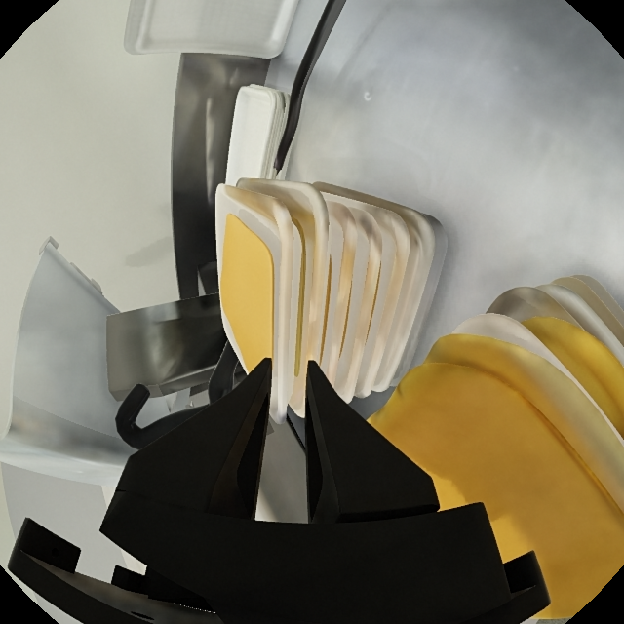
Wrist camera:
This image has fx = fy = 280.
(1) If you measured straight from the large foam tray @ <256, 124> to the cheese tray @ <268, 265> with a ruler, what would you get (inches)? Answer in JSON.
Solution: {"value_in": 10.2}
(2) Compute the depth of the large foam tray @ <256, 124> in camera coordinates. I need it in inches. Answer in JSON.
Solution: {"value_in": 11.0}
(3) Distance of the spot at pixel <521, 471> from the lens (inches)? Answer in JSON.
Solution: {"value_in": 2.4}
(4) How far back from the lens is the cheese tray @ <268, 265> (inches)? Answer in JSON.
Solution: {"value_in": 5.3}
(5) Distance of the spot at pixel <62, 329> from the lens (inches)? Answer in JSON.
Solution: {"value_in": 8.8}
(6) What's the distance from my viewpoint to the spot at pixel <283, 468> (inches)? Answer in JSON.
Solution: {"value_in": 10.4}
